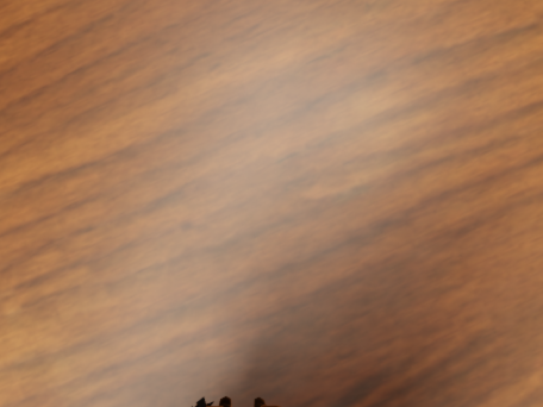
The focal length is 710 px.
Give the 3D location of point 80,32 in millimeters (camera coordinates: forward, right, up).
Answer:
(162, -44, 39)

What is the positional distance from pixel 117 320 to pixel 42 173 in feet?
0.122

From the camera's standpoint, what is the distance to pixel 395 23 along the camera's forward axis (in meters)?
0.162

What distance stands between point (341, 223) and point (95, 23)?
0.237ft

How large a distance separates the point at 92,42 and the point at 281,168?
0.172ft

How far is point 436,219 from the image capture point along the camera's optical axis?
0.509 feet

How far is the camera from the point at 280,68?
0.527 ft

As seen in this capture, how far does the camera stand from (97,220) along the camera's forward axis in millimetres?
155

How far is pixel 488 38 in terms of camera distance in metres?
0.162

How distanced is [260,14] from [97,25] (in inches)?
1.47

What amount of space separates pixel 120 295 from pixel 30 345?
0.073ft

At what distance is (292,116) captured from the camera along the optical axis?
15.9cm

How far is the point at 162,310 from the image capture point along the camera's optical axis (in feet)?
0.498

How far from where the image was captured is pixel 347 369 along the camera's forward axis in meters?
0.150

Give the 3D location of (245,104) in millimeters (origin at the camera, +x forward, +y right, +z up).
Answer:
(159, -6, 22)

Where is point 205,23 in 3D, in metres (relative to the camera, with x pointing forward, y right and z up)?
(0.163, -0.015, 0.041)

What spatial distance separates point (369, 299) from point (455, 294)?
1.8 cm

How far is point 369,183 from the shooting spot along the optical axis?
156 millimetres
